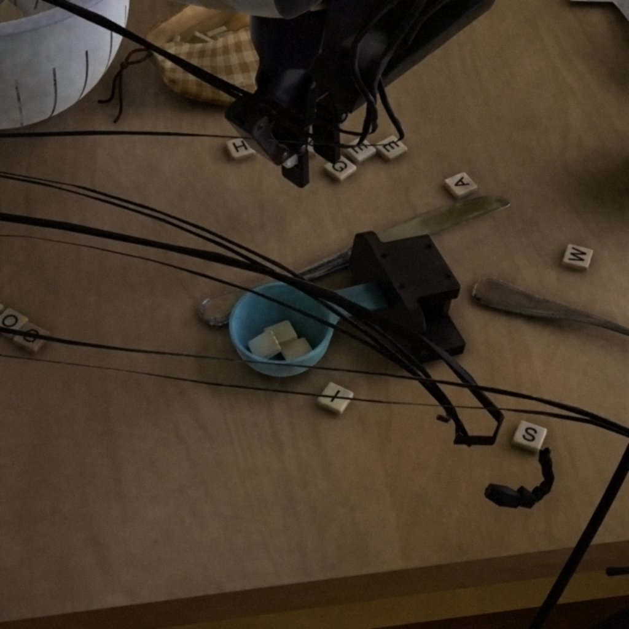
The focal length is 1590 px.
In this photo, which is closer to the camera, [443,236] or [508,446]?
[508,446]

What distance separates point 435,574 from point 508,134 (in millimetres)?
393

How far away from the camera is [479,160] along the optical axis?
122.5 centimetres

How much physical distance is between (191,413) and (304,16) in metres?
0.274

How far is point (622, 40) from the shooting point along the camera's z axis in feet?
4.312

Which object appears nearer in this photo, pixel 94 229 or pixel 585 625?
pixel 94 229

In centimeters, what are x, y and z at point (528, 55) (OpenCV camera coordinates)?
(17.5, -21.1, 130.1)

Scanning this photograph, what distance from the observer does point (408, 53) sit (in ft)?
3.161

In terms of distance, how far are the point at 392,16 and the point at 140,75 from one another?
0.362 metres

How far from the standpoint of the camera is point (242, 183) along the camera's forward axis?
120.7 centimetres

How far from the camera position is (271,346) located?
42.76 inches

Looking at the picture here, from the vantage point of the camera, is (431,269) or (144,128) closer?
(431,269)

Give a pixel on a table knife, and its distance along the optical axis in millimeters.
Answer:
(413,227), 1175 millimeters

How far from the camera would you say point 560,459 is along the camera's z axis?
1.048m

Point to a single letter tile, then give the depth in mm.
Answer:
(464, 184), 1201 mm

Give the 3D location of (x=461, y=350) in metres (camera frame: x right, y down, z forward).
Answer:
(0.101, 0.025, 1.099)

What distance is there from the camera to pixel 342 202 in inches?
47.06

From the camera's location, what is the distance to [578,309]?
113.0 cm

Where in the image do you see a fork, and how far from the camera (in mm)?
(510, 296), 1130 mm

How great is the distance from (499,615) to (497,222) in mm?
768
